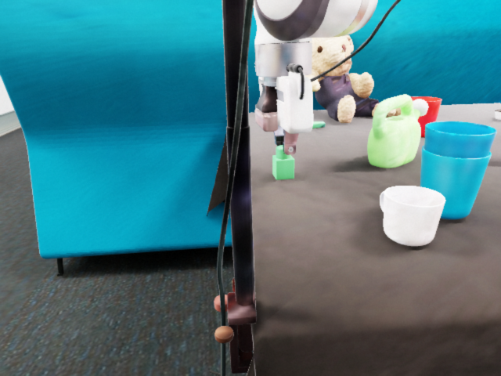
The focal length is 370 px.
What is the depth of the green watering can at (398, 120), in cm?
65.2
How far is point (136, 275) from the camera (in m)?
1.329
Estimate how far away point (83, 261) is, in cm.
142.5
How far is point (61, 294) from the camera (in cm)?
123.9
